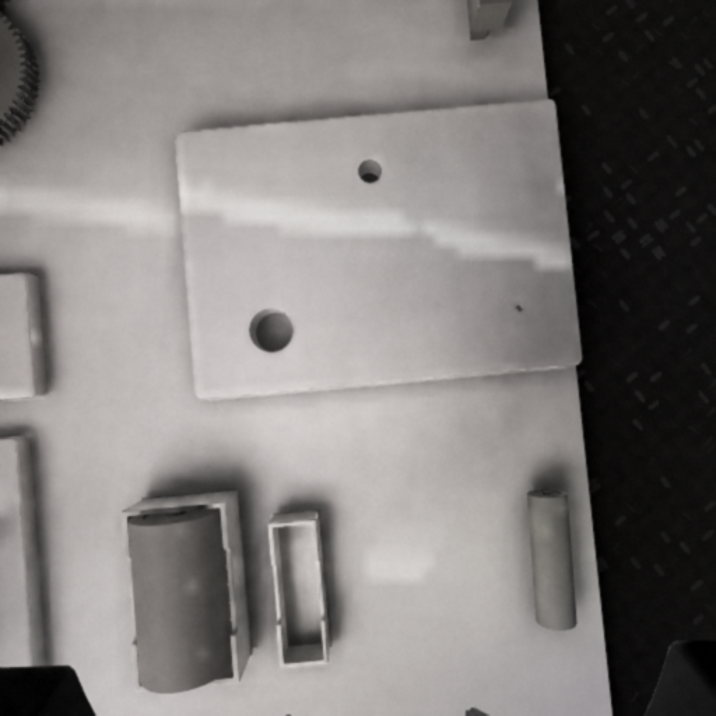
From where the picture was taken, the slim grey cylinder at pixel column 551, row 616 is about 205 millimetres away.
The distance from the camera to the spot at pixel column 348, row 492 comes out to 221 millimetres.
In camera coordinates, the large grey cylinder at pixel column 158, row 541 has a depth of 187 millimetres.
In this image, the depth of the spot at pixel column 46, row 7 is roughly 228 millimetres.
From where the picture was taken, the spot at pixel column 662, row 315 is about 231 millimetres away.
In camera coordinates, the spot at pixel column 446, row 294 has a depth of 210 millimetres.
